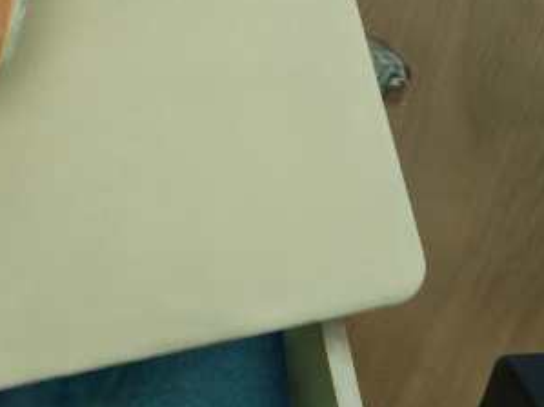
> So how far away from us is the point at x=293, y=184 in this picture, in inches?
approximately 6.2 inches
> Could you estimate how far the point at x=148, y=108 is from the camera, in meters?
approximately 0.153 meters
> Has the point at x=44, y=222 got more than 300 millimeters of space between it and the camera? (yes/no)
no
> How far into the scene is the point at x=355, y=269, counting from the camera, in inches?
approximately 6.2 inches
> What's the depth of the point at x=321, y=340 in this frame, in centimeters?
approximately 17.0 centimeters
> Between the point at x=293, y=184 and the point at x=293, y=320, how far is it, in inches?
approximately 1.1 inches
